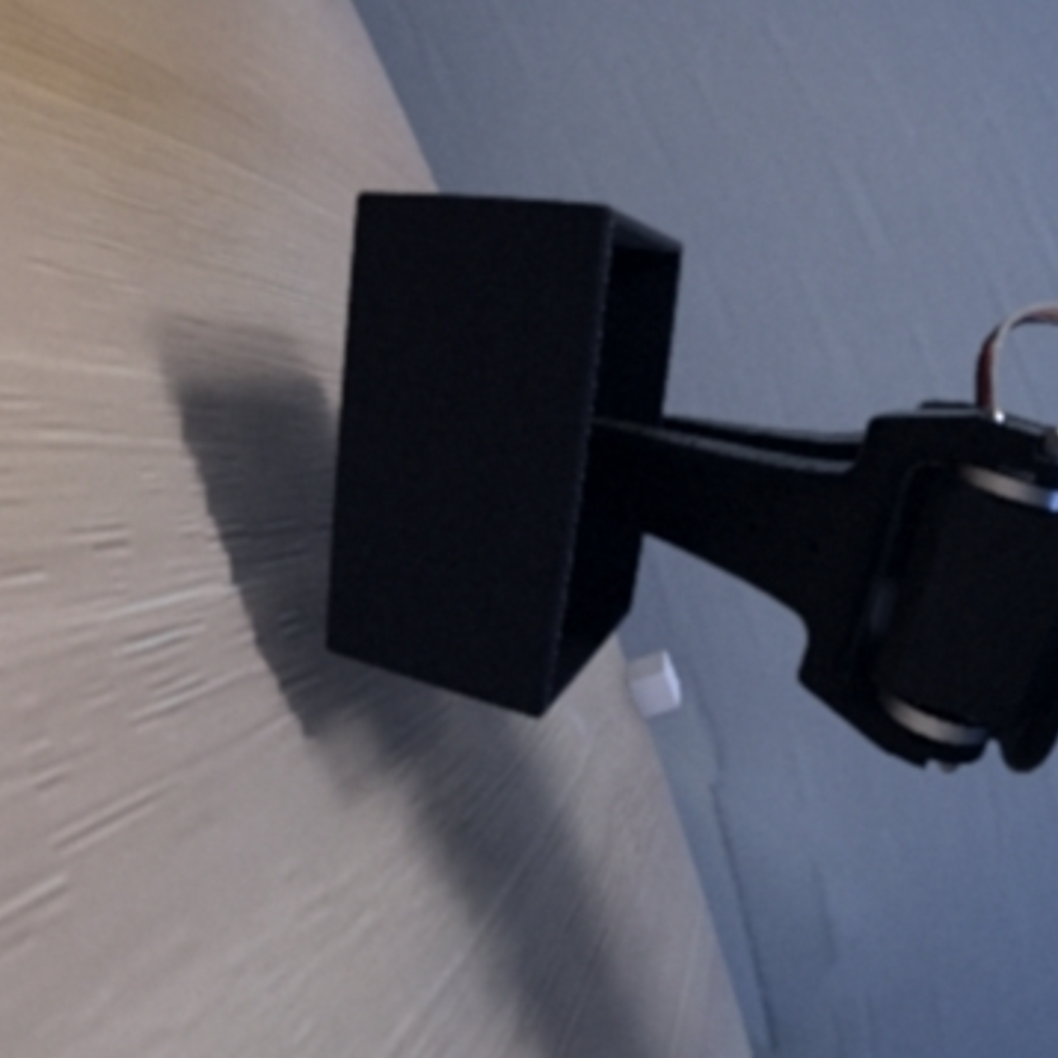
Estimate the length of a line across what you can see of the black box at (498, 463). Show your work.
Real size ≈ 6.9 cm
Edges: (479, 702), (521, 198)
Size in the image = sqrt((521 - 479)^2 + (702 - 198)^2) = 506 px
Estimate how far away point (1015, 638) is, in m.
0.091
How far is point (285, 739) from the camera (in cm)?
13.9
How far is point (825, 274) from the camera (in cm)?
38.6
